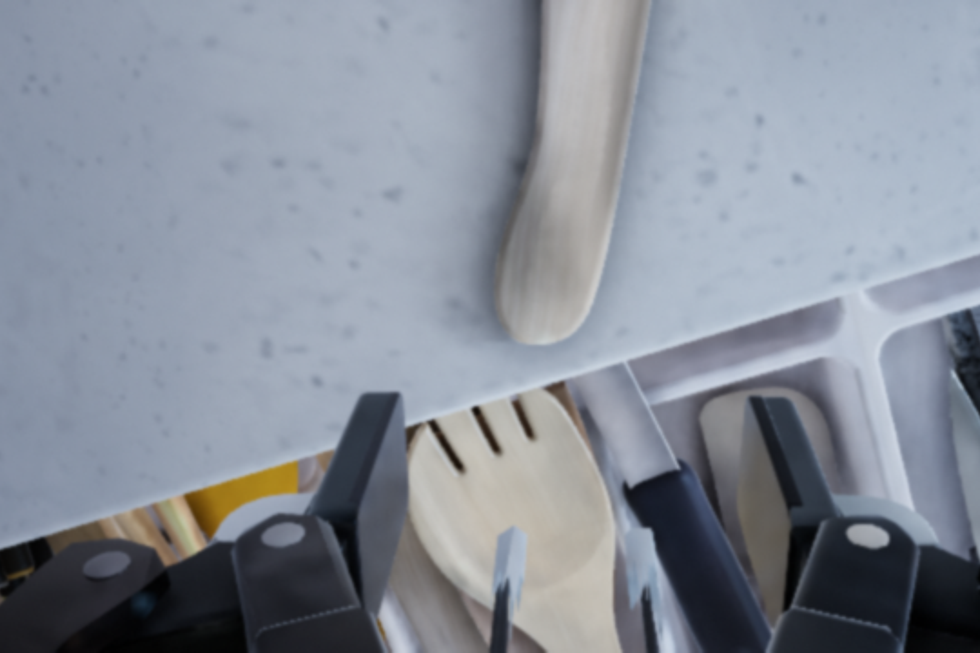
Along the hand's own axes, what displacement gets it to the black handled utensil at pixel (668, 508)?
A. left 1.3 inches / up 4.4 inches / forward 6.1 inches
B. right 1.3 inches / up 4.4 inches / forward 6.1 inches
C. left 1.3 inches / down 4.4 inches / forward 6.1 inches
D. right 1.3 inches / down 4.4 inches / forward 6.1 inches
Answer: D. right 1.3 inches / down 4.4 inches / forward 6.1 inches
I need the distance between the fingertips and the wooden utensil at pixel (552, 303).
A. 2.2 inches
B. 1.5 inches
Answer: A. 2.2 inches
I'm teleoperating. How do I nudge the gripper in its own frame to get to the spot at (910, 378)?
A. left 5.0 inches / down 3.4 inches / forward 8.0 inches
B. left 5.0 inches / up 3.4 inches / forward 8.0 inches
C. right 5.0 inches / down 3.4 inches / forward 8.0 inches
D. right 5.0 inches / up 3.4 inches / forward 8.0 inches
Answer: C. right 5.0 inches / down 3.4 inches / forward 8.0 inches
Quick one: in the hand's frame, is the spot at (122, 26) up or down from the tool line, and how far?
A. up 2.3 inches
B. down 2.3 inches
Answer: A. up 2.3 inches
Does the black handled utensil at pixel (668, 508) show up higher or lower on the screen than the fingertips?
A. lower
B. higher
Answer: A. lower
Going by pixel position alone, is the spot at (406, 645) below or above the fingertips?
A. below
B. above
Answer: A. below
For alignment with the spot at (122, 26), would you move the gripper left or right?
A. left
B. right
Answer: A. left
